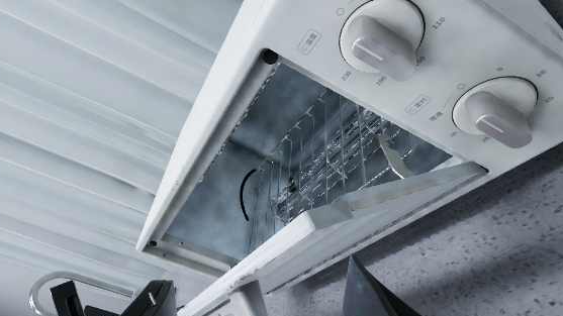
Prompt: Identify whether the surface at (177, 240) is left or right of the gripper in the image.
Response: It's left for the surface at (177, 240).

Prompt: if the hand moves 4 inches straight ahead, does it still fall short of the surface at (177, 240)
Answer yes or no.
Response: yes

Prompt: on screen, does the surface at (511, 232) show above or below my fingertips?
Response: In the image, the surface at (511, 232) is above the fingertips.

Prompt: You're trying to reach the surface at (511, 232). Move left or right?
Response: I'm going with right.

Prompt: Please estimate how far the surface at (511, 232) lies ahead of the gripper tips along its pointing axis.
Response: I'd say 4 inches.

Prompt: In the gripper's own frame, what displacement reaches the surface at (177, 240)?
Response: Move the gripper 3 inches left, 5 inches down and 10 inches forward.

